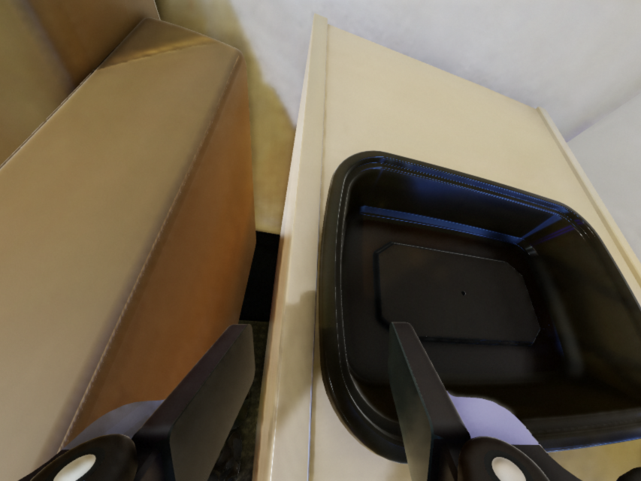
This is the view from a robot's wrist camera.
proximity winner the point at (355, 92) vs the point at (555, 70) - the point at (355, 92)
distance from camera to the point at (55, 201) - 16.4 cm
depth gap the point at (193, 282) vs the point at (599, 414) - 15.6 cm
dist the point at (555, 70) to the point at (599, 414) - 43.0 cm
